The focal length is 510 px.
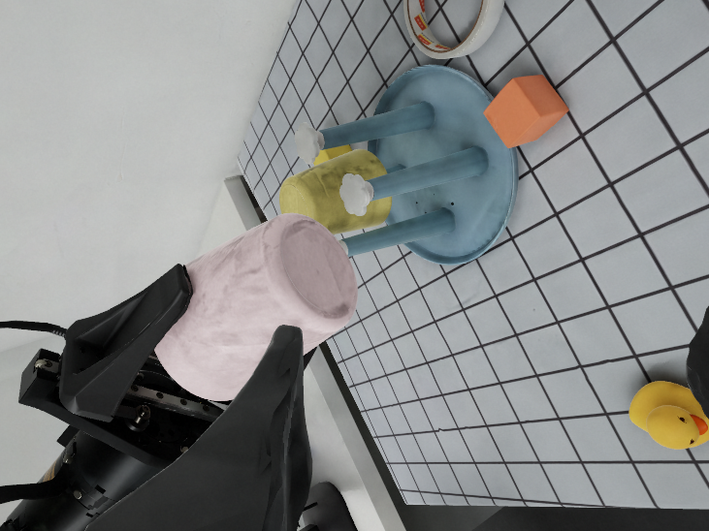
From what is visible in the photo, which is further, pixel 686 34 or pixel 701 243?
pixel 701 243

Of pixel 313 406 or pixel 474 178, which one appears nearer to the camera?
pixel 474 178

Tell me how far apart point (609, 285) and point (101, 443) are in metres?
0.353

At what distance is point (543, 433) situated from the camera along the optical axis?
48.2cm

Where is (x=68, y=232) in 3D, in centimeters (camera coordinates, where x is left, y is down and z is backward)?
(47.7, -5.6, -80.2)

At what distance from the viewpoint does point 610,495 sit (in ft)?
1.453

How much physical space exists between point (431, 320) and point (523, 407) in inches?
4.97

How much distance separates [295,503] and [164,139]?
703 mm

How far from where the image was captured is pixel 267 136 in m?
0.744

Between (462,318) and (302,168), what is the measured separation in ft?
1.008

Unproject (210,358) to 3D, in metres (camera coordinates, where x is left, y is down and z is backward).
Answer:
(0.065, 0.042, -0.223)

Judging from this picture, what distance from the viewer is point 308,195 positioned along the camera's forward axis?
428 mm

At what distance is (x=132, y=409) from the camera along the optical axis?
24.3 centimetres

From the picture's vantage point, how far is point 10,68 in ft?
1.570

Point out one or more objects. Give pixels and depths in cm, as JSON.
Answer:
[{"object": "orange block", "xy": [508, 114], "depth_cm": 37.4}, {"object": "blue cup stand", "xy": [426, 176], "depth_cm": 40.5}]

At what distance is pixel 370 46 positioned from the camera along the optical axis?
0.517m

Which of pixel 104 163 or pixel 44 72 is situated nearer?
pixel 44 72

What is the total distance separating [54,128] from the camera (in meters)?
0.581
